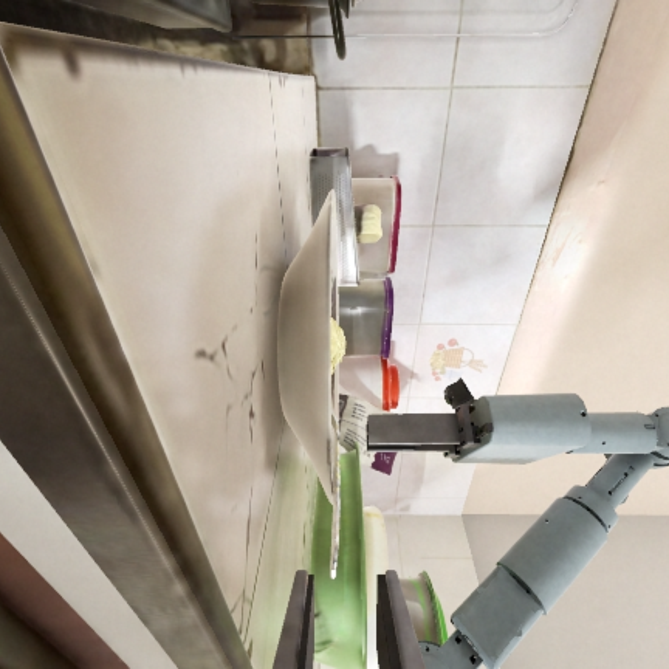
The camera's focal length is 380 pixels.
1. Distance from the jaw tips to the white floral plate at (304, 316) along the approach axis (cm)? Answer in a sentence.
Depth-wise, along the approach, the white floral plate lies in front of the fingers by 8.1 centimeters.
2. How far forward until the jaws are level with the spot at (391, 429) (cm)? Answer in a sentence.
Moving straight along its axis, the tool tip reaches the level of the spot at (391, 429) after 24.2 centimeters.
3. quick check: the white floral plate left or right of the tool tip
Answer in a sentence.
The lateral correction needed for the white floral plate is to the left.
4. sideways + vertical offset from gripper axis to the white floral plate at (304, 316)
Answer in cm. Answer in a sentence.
In the gripper's frame, pointing the fingers straight at the white floral plate at (304, 316) calls for a shift of 2.2 centimeters left and 10.5 centimeters up.
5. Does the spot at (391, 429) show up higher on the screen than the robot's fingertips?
Yes.
